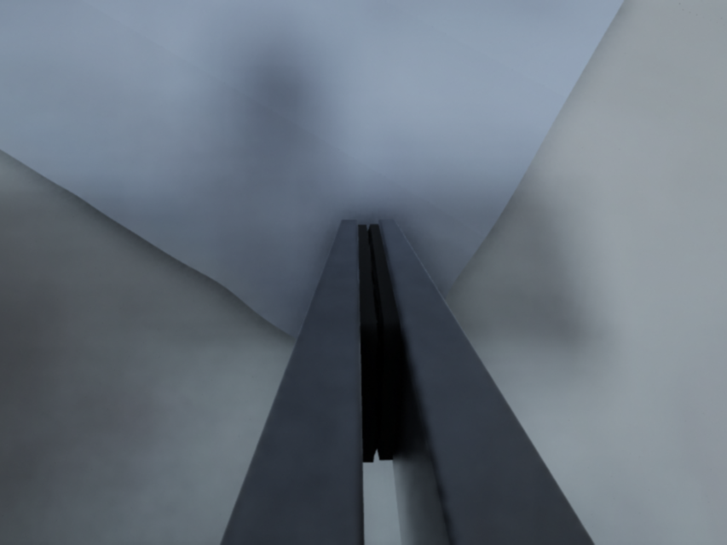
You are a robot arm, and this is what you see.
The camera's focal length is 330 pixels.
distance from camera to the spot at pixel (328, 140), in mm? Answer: Around 98 mm.
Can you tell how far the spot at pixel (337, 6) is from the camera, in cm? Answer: Around 10.6 cm.
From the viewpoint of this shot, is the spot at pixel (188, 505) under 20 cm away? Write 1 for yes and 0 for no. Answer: 1
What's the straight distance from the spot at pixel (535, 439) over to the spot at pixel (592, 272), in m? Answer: Around 0.048 m.
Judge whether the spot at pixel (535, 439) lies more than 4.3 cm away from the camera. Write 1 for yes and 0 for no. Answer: 1
